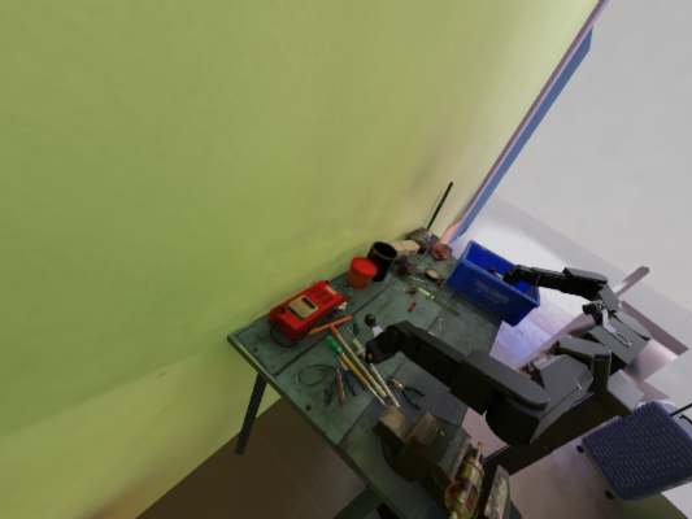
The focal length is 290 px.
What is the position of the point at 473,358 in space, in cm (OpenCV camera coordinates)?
(28.3, 22.2, 63.8)

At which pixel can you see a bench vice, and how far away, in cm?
(421,445), 64.0 cm

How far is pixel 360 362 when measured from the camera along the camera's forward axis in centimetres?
92.2

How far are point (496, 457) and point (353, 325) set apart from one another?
0.812 m

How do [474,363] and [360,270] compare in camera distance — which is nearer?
[474,363]

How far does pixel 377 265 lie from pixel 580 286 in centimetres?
93.1

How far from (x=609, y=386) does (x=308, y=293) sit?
980 millimetres

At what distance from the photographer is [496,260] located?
157.9 centimetres

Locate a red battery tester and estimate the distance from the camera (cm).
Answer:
(322, 296), 103.2 cm

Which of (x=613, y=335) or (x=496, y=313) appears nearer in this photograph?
(x=613, y=335)

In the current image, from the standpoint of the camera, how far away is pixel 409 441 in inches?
25.96

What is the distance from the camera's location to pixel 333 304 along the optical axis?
3.341 feet

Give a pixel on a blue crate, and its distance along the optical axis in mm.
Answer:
[474, 260], 1641 mm

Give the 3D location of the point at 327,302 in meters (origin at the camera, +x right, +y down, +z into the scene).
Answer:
(-0.064, 0.154, 1.015)

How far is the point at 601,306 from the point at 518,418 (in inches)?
24.35

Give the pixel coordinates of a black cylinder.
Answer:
(377, 254)

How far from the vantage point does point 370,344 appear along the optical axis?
33.02 inches

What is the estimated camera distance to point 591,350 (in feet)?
2.466

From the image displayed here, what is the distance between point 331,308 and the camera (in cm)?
98.2

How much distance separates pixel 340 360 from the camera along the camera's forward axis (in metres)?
0.911

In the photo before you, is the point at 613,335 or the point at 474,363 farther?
the point at 613,335
